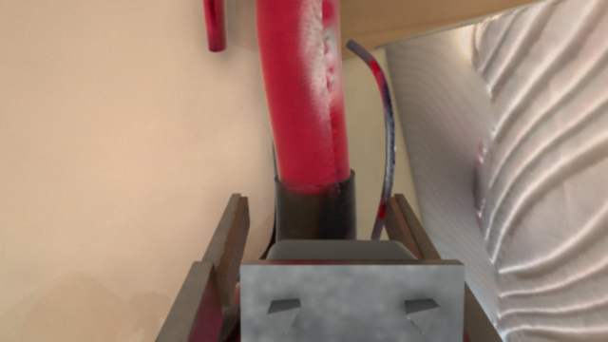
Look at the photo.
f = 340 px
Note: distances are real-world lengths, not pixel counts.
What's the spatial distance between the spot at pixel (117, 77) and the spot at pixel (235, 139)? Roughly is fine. 8 centimetres
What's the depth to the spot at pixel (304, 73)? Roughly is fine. 12 centimetres
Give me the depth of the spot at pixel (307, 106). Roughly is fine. 13 centimetres
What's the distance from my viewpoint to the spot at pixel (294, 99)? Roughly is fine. 12 centimetres
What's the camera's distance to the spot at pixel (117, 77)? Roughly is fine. 20 centimetres
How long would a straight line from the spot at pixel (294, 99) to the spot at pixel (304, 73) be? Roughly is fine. 1 centimetre
